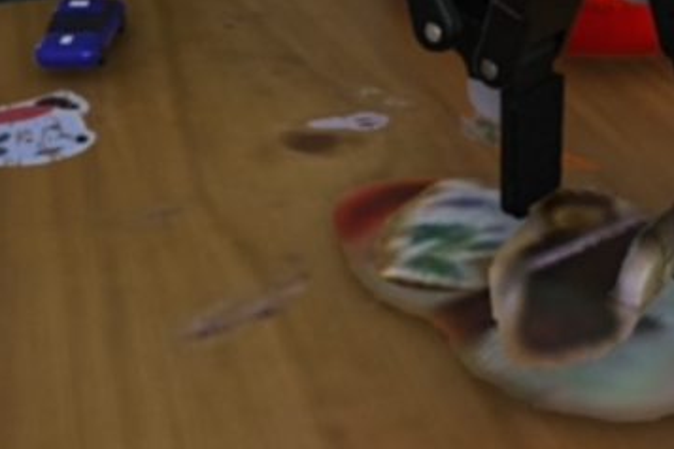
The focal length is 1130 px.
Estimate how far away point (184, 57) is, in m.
0.492
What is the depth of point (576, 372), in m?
0.300
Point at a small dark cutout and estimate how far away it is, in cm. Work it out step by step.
Location: (561, 276)
Opposite edges: (489, 278), (670, 278)
Apparent size = 670 - 489 = 181 px
Real size ≈ 4.6 cm
Distance = focal length × real size / apparent size = 1130 × 4.6 / 181 = 28.7 cm
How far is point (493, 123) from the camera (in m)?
0.437
